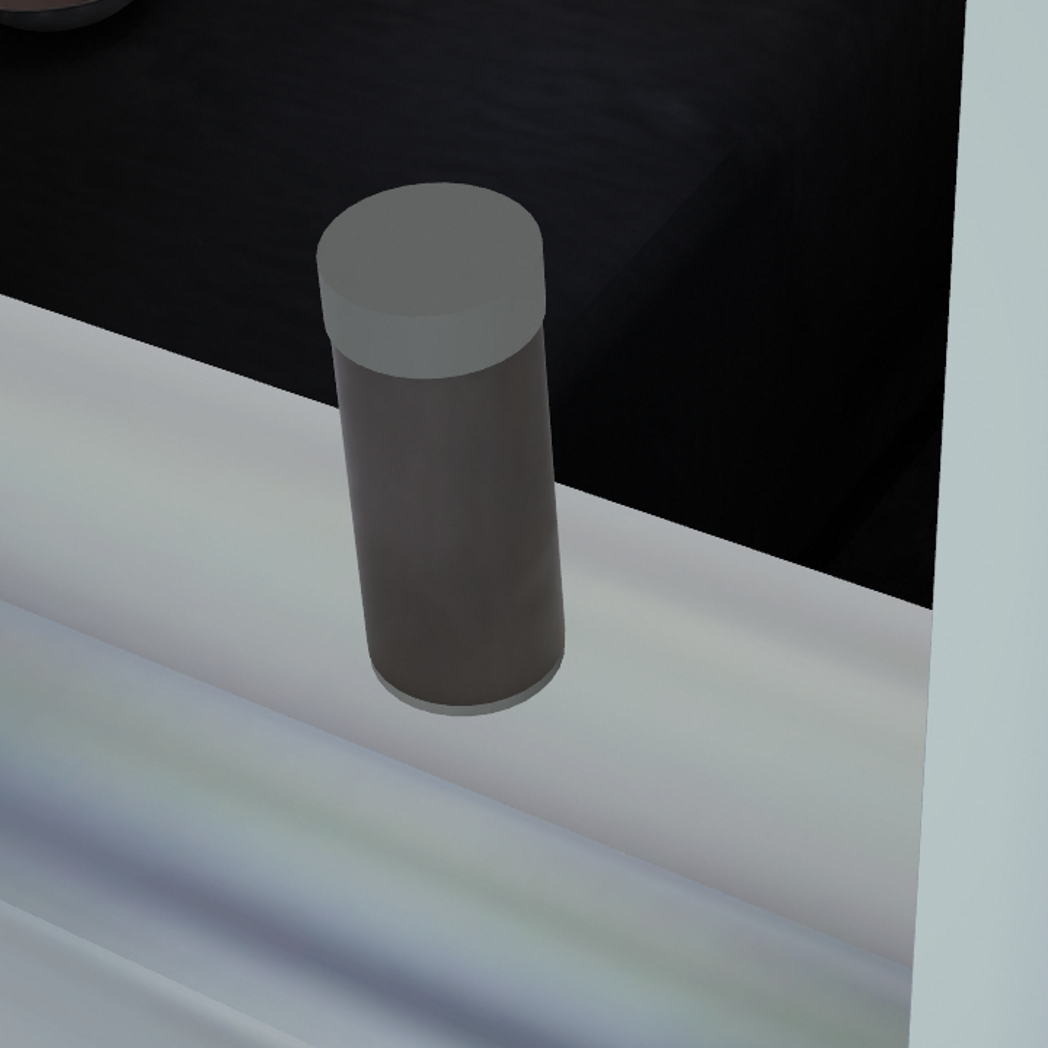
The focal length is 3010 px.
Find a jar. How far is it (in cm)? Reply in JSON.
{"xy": [460, 609], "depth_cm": 66.5}
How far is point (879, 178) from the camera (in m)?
1.814
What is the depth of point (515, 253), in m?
0.626
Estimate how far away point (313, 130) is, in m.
1.703
